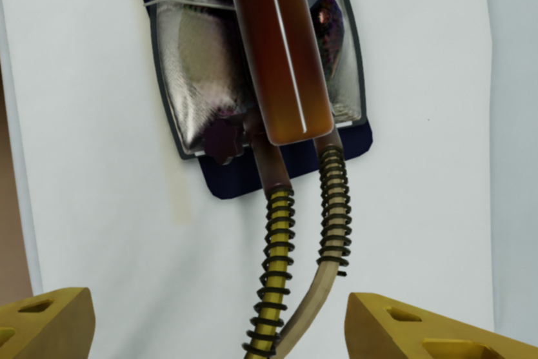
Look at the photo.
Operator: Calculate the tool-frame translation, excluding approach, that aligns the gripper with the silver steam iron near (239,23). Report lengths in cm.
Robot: right 0.7 cm, up 5.1 cm
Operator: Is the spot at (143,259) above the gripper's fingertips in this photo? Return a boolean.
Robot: true
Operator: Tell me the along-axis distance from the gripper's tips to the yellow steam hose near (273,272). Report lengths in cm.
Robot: roughly 5.1 cm
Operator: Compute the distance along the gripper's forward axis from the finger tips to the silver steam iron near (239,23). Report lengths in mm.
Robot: roughly 109 mm
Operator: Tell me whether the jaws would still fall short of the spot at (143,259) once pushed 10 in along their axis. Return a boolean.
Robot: false
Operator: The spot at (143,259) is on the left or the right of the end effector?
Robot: left
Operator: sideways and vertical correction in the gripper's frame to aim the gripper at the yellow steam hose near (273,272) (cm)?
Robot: right 2.1 cm, down 3.5 cm
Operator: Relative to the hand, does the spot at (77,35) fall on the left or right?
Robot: left
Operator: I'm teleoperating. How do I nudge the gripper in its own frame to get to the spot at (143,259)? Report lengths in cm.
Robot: left 5.6 cm, down 11.8 cm, forward 15.2 cm
